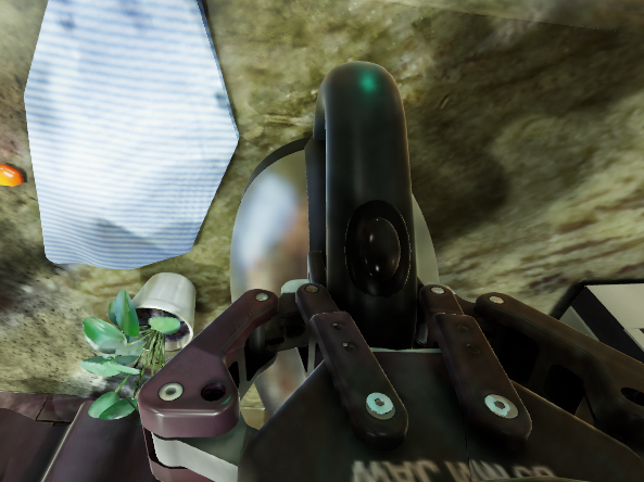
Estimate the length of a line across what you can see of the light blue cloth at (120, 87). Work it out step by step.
Actual size ≈ 15.3 cm
Edge pixels: (25, 102), (221, 73)
Apparent size = √((221 - 25)² + (102 - 73)²) = 198 px
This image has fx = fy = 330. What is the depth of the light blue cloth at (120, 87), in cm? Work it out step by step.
Distance from the camera = focal length · actual size / apparent size = 330 · 15.3 / 198 = 25.5 cm
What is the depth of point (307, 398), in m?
0.079
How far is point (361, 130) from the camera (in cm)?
12.8
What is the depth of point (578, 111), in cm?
26.4
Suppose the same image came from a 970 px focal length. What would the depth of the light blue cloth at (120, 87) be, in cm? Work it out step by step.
Distance from the camera = focal length · actual size / apparent size = 970 · 15.3 / 198 = 75.0 cm
